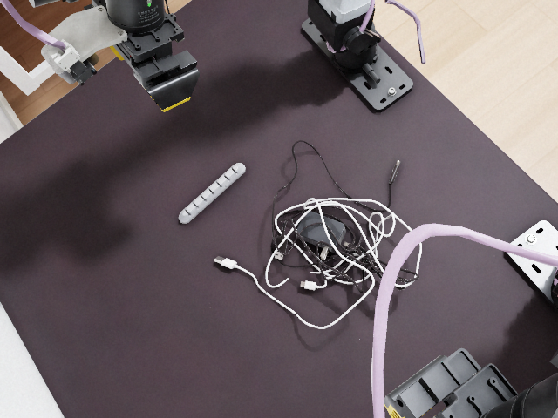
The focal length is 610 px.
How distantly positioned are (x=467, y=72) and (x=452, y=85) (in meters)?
0.06

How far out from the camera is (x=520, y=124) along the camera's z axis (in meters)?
1.63

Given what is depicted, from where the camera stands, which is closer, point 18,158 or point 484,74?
point 18,158

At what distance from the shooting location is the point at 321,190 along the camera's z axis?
0.88 meters

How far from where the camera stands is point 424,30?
177.1 centimetres

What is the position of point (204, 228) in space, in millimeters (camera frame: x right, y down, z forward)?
(-108, 29, 894)

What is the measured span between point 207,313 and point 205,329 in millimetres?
22

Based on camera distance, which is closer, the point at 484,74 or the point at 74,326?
the point at 74,326

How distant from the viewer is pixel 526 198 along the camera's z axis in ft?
2.73

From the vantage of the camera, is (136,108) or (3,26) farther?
(3,26)

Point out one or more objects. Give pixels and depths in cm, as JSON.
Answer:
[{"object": "white cable", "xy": [218, 259], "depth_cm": 86.3}, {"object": "black cable", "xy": [280, 240], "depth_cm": 84.1}]

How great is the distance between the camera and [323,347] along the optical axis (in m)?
0.81

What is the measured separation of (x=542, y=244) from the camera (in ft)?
2.62

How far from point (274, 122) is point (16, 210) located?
1.382 ft

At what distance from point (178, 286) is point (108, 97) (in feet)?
1.13

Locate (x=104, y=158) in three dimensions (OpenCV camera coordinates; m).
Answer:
(-0.273, -0.078, 0.960)

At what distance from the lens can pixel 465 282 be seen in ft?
2.65

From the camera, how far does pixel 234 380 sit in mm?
817
